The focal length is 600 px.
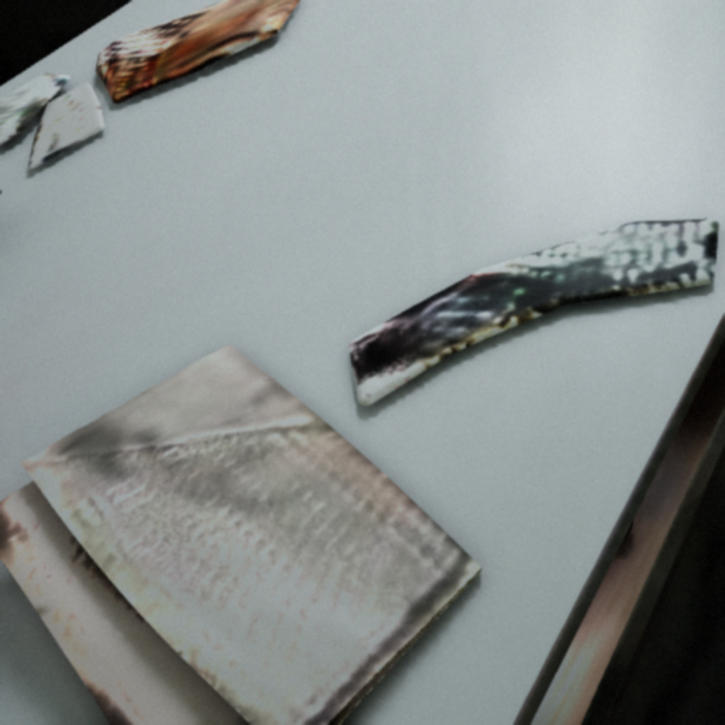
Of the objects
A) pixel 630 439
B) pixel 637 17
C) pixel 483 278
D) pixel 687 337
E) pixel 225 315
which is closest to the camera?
pixel 630 439

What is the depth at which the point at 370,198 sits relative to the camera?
36.8cm

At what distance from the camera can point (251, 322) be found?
32.4 cm

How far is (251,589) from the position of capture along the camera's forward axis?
21.5 cm

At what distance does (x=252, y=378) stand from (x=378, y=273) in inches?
3.55

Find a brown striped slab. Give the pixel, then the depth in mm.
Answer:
(187, 40), 563 mm

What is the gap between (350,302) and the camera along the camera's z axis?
0.315 m

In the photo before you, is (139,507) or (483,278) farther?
(483,278)

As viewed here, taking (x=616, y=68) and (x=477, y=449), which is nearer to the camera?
(x=477, y=449)

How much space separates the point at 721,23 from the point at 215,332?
385 mm

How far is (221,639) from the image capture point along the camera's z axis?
0.205m

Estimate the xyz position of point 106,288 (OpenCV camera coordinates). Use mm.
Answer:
(-162, -47, 378)

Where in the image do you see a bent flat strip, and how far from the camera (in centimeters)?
[487,293], 28.8 centimeters

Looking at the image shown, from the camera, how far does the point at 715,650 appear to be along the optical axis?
0.358m

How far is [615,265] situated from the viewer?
27.9 centimetres

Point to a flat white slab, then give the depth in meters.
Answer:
(75,118), 0.550 meters

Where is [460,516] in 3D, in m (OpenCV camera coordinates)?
(0.037, 0.058, 0.227)

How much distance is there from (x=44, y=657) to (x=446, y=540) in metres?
0.164

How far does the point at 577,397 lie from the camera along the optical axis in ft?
0.807

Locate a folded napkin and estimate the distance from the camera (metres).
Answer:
(126, 521), 0.239 metres

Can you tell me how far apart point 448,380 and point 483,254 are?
8.3cm
